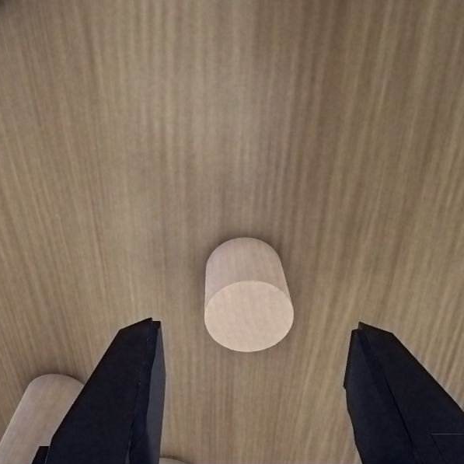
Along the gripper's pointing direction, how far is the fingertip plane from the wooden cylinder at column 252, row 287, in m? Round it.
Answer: 0.02 m
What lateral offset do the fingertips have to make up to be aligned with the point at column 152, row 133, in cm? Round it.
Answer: 3 cm to the left
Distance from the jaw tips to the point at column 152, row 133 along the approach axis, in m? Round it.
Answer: 0.05 m
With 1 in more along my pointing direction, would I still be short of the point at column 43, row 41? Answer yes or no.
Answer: Yes
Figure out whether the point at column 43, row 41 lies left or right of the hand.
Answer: Left
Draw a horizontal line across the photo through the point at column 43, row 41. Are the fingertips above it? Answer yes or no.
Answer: No
